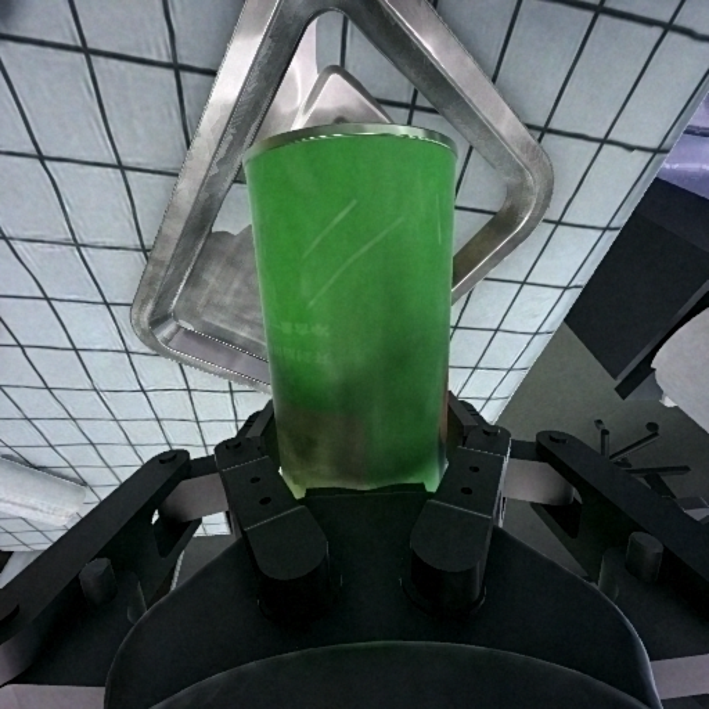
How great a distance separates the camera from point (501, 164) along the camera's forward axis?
18.8 centimetres

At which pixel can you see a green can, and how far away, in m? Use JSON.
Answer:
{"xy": [380, 324], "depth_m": 0.091}

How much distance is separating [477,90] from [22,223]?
0.840 ft

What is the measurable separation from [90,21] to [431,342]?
19.8 centimetres

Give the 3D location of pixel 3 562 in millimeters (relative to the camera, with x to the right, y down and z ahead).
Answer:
(-547, 325, 520)

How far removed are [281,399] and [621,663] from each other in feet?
0.302

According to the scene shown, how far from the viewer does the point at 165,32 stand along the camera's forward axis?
5.74 inches

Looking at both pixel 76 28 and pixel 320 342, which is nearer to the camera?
pixel 320 342

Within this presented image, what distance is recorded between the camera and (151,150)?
174mm

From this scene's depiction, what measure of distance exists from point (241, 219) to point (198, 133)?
5.0 centimetres

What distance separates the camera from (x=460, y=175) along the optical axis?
0.195 m

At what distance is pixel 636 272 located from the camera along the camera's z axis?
0.335 metres

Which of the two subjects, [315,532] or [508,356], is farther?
[508,356]

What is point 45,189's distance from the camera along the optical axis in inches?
7.23

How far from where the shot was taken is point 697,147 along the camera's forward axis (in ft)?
1.761

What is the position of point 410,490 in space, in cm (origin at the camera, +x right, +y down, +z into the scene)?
(1.4, 3.5, 8.5)

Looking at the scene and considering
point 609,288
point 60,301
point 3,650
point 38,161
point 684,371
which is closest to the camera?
point 3,650

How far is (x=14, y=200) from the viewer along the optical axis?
0.608 feet
